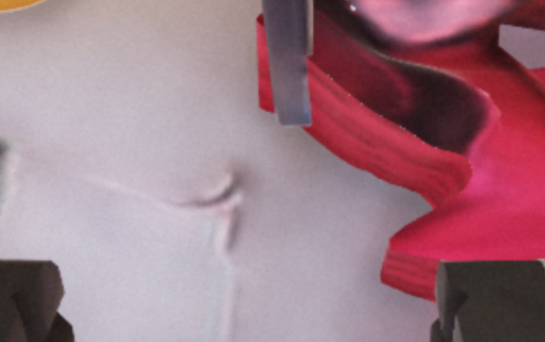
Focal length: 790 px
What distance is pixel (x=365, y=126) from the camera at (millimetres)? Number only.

176

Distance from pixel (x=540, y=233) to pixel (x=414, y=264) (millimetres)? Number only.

30

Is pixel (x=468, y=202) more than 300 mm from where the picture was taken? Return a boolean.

False

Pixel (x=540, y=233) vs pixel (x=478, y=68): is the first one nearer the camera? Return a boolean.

True

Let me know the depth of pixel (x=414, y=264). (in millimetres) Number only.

173

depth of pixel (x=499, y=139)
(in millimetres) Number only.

167

